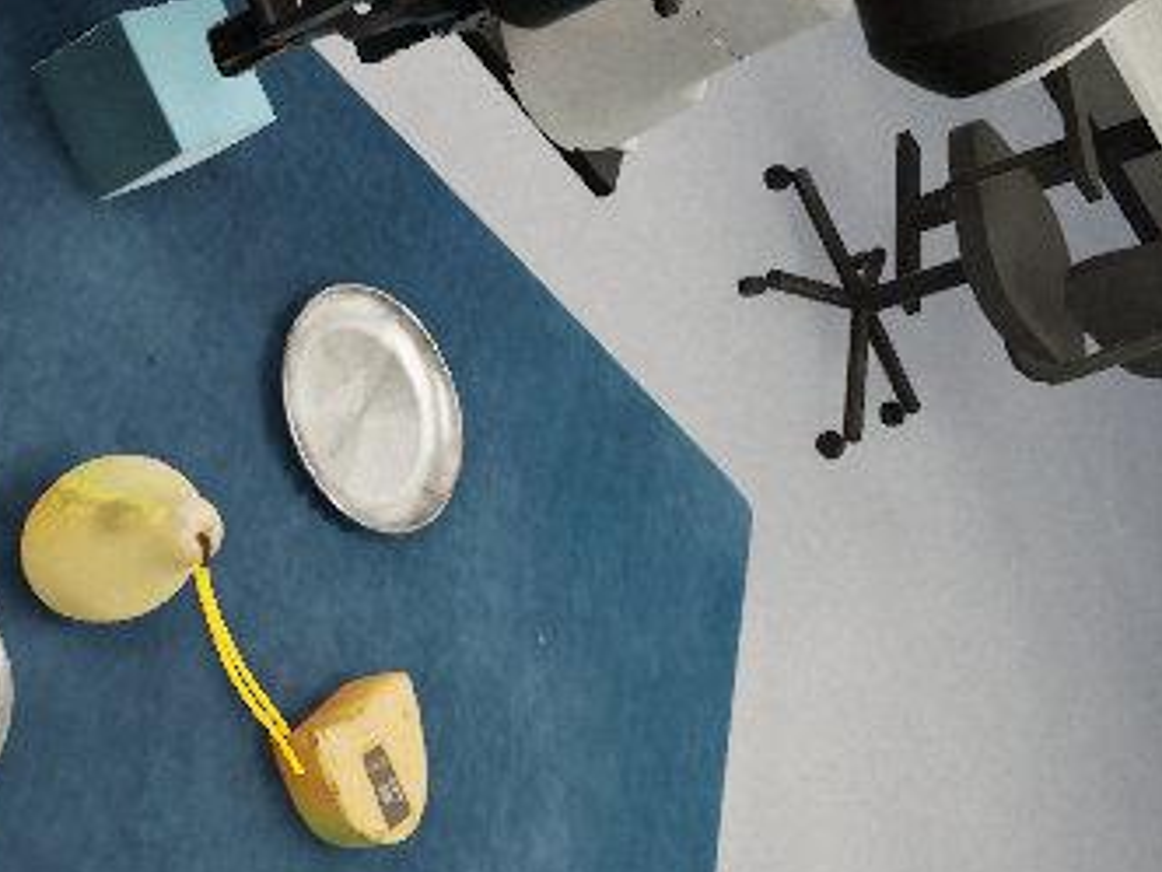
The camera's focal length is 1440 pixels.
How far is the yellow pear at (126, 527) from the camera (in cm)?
57.1
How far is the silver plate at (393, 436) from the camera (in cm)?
80.7
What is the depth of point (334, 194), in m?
0.823
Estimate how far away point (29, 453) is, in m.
0.613
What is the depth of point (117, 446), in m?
0.650
